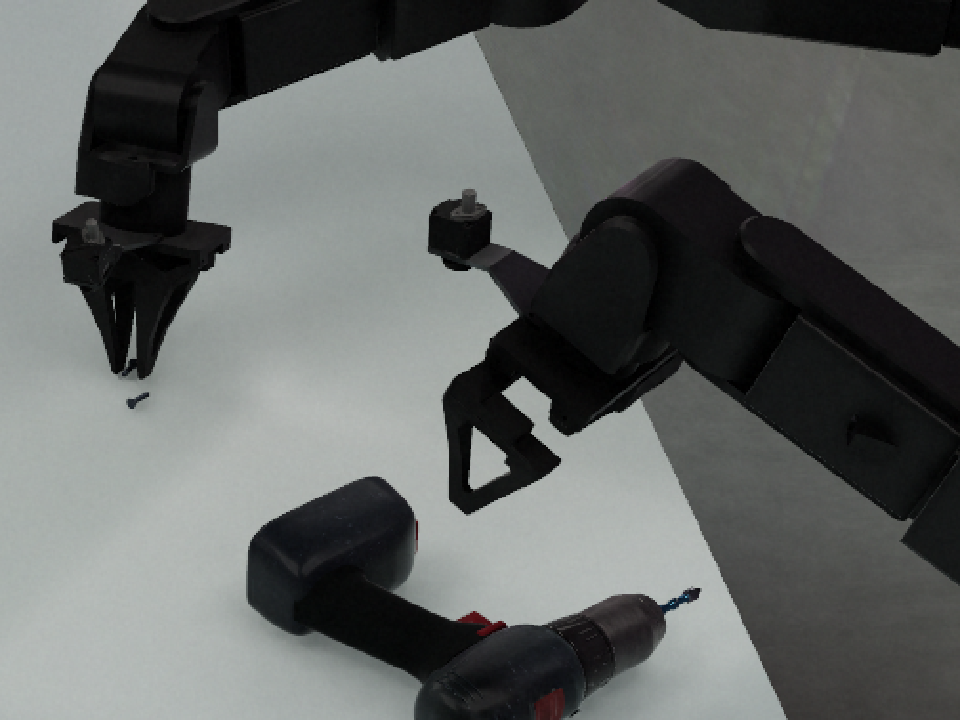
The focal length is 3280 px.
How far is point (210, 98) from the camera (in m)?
2.072
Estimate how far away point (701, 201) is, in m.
1.623
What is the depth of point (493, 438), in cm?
166.4
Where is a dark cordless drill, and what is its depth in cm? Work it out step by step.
Location: (523, 671)
Opposite edges: (248, 562), (602, 685)
Apparent size = √((602 − 248)² + (685 − 562)²) = 375 px
Physical size ≈ 21.9 cm
Distance = focal length × physical size / apparent size = 3280 × 21.9 / 375 = 191.6 cm
